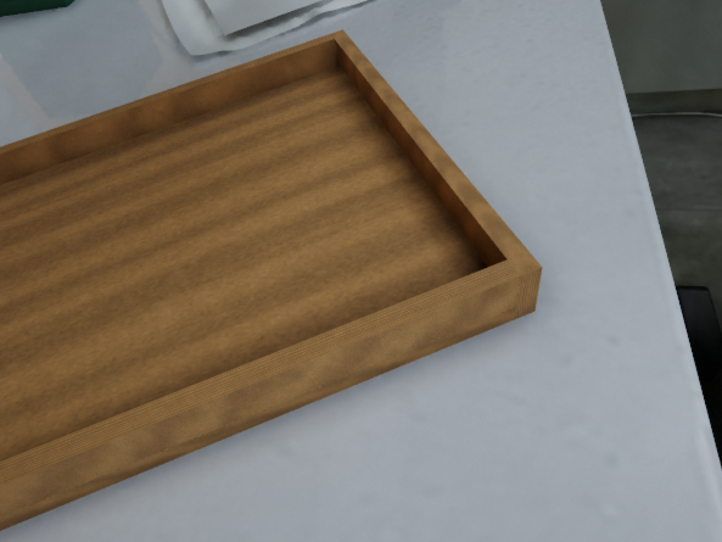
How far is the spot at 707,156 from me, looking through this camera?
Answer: Looking through the camera, the spot at 707,156 is about 139.6 cm away.
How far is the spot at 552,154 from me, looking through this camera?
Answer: Looking through the camera, the spot at 552,154 is about 23.4 cm away.
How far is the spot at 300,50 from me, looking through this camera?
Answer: Looking through the camera, the spot at 300,50 is about 29.1 cm away.
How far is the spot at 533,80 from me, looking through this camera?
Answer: Looking through the camera, the spot at 533,80 is about 27.5 cm away.
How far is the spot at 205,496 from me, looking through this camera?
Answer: Looking through the camera, the spot at 205,496 is about 15.8 cm away.
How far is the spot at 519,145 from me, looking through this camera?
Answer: Looking through the camera, the spot at 519,145 is about 24.2 cm away.
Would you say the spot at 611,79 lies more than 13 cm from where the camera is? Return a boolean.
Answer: True
